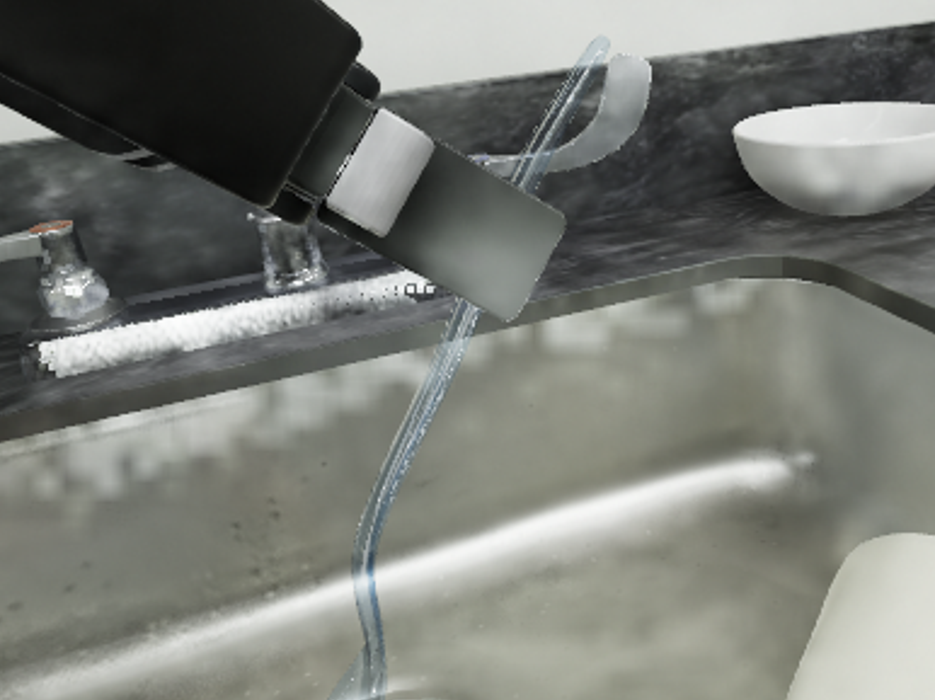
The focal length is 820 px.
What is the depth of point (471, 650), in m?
0.388
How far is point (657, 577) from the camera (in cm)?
42.1
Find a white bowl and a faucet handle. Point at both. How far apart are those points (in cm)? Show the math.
White bowl: pixel (822, 163), depth ≈ 45.4 cm
Faucet handle: pixel (604, 127), depth ≈ 44.4 cm
Gap in the image plane ≈ 12.2 cm
Depth gap = 45.4 - 44.4 = 1.0 cm
Total distance = √(gap in the image plane² + depth gap²) = √(12.2² + 1.0²) = 12.2 cm
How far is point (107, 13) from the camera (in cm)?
8.7
